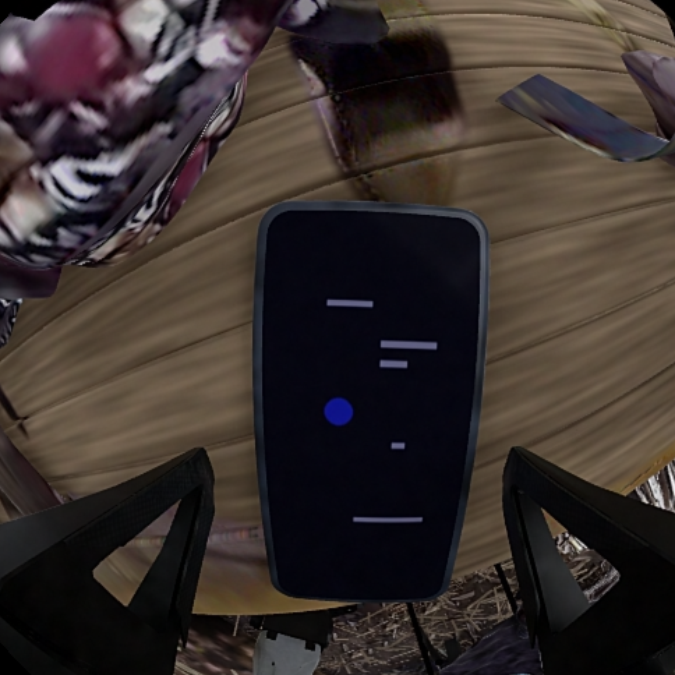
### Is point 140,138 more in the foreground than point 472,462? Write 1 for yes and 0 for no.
1

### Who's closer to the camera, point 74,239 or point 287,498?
point 74,239

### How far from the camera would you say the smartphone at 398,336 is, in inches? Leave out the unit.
4.1

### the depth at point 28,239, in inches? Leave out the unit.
2.8

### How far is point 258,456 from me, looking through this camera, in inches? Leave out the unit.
4.5

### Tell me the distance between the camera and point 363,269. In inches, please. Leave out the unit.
4.1

